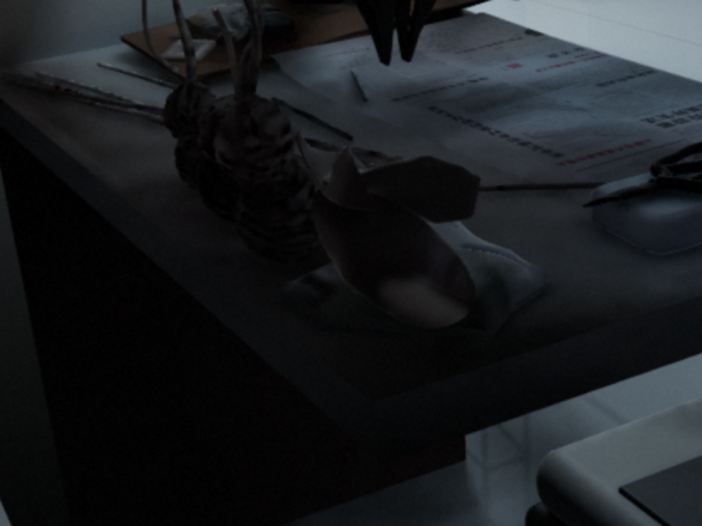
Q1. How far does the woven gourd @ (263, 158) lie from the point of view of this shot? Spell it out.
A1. Seventy-seven centimetres

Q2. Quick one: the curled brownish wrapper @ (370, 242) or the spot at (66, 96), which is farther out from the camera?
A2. The spot at (66, 96)

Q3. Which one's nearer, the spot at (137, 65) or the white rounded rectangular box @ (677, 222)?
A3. The white rounded rectangular box @ (677, 222)

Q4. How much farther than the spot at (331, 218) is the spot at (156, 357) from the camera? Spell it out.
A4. Ninety-four centimetres

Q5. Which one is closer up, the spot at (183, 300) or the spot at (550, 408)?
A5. The spot at (183, 300)

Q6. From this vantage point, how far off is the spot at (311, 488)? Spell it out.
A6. One hundred eighty centimetres

